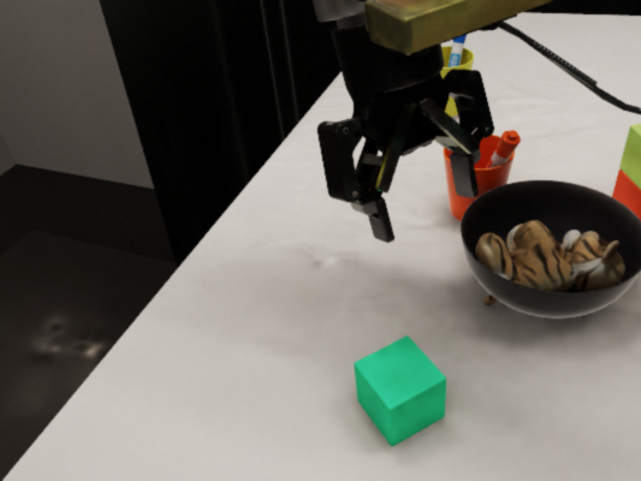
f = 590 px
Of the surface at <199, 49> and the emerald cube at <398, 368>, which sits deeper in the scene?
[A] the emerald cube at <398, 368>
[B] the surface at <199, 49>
B
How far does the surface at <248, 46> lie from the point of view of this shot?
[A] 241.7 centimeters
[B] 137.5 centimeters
B
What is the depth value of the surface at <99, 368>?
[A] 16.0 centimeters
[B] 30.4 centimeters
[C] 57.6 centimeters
C
